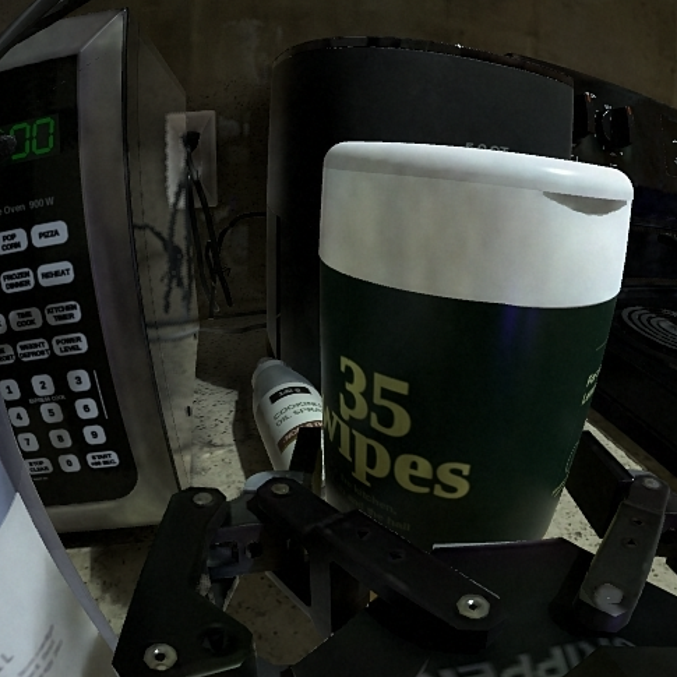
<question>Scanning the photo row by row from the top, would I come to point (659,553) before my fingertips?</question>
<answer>nope</answer>
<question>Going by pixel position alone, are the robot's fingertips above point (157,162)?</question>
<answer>nope</answer>
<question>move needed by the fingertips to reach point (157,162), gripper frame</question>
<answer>left by 14.7 centimetres, then up by 12.0 centimetres, then forward by 10.6 centimetres</answer>
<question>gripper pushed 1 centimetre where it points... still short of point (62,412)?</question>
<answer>yep</answer>
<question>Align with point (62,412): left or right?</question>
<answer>left</answer>
